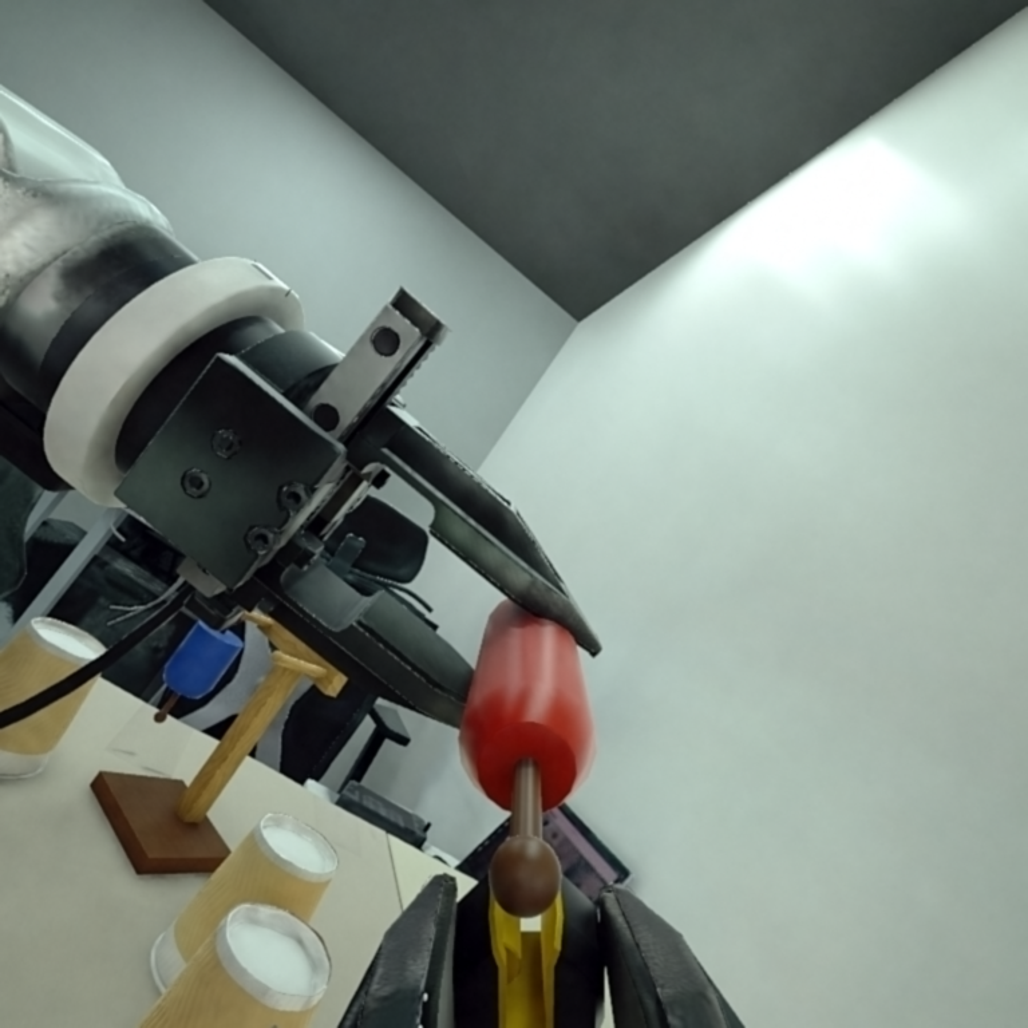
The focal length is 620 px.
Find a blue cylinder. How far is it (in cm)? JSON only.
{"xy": [201, 651], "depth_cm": 44.4}
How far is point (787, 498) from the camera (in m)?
1.130
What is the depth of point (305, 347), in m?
0.136
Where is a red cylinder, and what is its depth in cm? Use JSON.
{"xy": [524, 734], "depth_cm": 10.1}
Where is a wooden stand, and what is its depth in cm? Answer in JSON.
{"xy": [157, 842], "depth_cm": 40.7}
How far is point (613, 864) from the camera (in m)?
0.912
